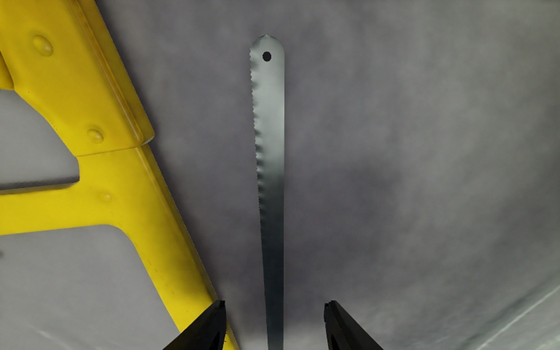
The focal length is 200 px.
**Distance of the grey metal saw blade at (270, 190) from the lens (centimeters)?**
8.8

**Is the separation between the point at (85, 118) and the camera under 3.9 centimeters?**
nope

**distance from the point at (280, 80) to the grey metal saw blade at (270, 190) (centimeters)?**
4.4

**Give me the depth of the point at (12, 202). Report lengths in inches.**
3.1

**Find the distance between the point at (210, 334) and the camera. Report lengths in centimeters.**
7.4

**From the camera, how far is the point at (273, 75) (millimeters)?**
68

